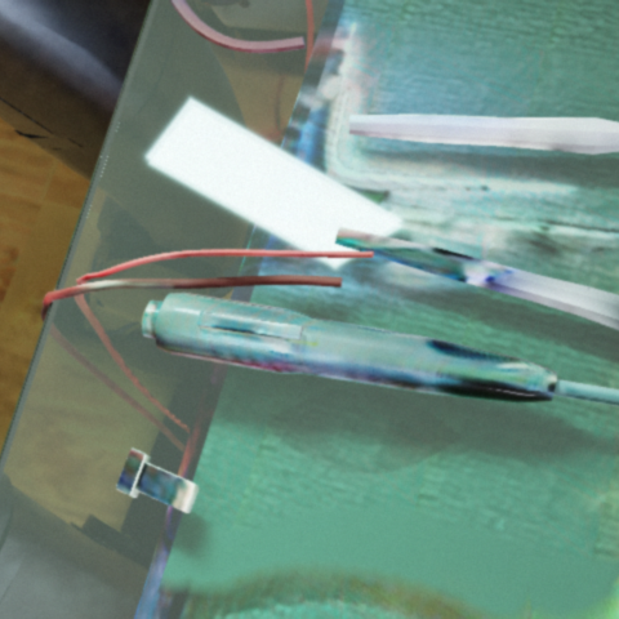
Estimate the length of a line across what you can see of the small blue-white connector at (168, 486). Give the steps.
Actual size: about 2.2 cm
Edge pixels: (122, 468), (195, 497)
Size in pixels = sqrt((195 - 122)^2 + (497 - 468)^2) = 79 px
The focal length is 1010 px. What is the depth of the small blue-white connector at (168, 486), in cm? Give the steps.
Distance = focal length * actual size / size in pixels = 1010 * 2.2 / 79 = 28.1 cm
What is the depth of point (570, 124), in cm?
28.0
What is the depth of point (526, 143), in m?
0.285
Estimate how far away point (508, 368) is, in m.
0.259
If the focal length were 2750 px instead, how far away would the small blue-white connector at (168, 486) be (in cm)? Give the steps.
Distance = focal length * actual size / size in pixels = 2750 * 2.2 / 79 = 76.6 cm
